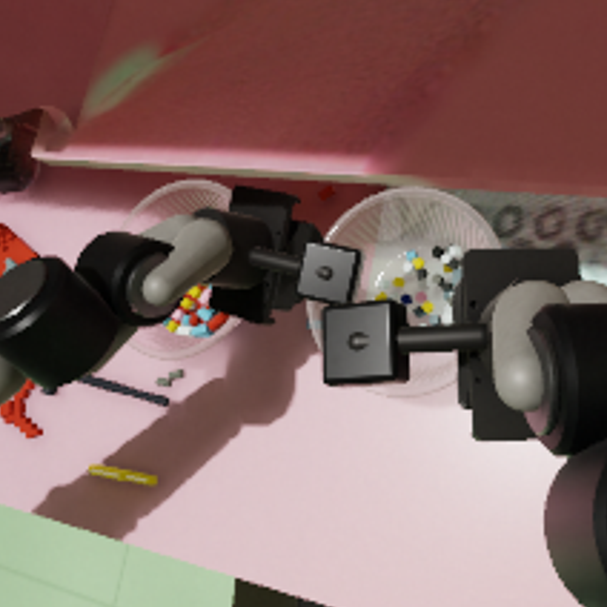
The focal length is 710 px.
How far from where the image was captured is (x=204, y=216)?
0.53 m

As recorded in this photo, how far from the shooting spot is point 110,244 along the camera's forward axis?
478mm

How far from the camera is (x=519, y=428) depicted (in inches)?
14.26

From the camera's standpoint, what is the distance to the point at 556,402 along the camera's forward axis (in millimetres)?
250

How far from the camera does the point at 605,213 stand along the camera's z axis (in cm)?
54.2

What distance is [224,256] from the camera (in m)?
0.51

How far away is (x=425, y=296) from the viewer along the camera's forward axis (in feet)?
1.94
